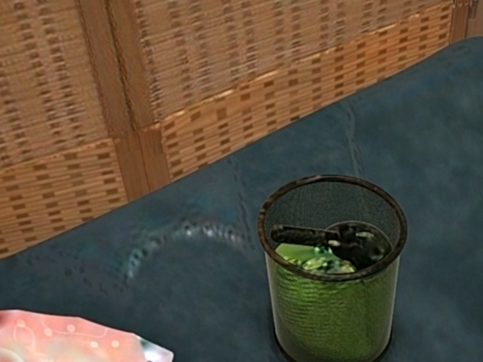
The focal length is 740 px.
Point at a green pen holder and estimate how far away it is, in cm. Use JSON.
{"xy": [323, 331], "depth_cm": 46.1}
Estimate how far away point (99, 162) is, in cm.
84.5
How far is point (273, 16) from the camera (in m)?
0.86
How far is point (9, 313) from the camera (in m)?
0.48
